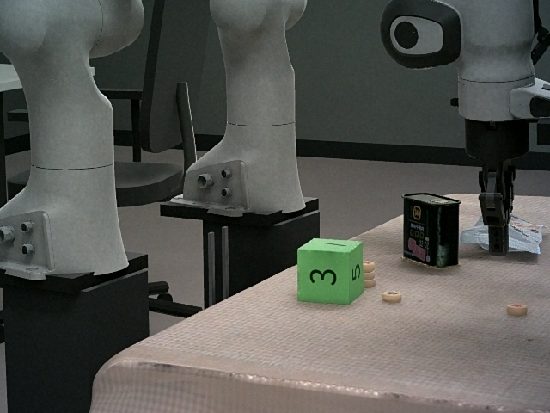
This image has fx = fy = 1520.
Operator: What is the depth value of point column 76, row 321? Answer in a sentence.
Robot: The z-distance from the camera to point column 76, row 321 is 1.98m.
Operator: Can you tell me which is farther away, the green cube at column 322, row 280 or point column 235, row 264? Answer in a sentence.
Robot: When the green cube at column 322, row 280 and point column 235, row 264 are compared by camera distance, the farther is point column 235, row 264.
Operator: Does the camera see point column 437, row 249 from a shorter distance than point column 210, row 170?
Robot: Yes.
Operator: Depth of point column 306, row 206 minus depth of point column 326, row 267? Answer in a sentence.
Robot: Depth-wise, point column 306, row 206 exceeds point column 326, row 267 by 0.61m.
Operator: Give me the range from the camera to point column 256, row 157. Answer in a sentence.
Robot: The depth of point column 256, row 157 is 2.41m.
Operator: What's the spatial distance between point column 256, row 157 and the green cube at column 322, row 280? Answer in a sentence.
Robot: Taking depth into account, point column 256, row 157 and the green cube at column 322, row 280 are 0.56m apart.
